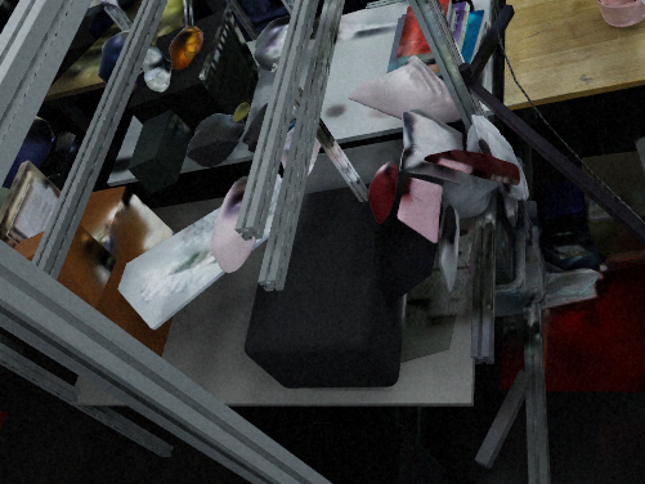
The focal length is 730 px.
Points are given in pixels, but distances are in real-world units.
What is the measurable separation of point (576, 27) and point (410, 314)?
34.46 inches

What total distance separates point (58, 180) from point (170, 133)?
1.399ft

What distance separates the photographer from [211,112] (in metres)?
2.275

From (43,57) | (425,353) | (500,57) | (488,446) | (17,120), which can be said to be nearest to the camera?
(17,120)

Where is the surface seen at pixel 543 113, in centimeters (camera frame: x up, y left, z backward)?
(48.8, -83.8, -282.0)

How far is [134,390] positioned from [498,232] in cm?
158.2

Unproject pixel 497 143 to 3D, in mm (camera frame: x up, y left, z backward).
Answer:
(255, -449, -1910)

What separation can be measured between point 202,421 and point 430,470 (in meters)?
1.492

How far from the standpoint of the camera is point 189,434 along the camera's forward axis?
0.749m

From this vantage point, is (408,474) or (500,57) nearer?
(408,474)

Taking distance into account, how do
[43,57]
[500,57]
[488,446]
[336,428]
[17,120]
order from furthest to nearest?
[500,57], [488,446], [336,428], [43,57], [17,120]

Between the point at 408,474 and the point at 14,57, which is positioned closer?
the point at 14,57

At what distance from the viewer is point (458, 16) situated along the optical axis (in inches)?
83.35

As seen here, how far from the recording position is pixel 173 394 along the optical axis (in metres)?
0.712

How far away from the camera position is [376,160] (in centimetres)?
203.2

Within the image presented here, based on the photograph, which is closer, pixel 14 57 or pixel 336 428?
pixel 14 57

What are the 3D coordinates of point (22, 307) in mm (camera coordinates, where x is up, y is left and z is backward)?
(-49, 226, -543)

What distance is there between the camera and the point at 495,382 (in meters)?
2.334

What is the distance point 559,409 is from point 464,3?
121.8 cm

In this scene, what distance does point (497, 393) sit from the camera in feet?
7.589

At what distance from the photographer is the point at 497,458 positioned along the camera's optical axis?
2.208 meters

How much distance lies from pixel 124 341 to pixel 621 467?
1.794 metres

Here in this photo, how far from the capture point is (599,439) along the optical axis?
211.8cm
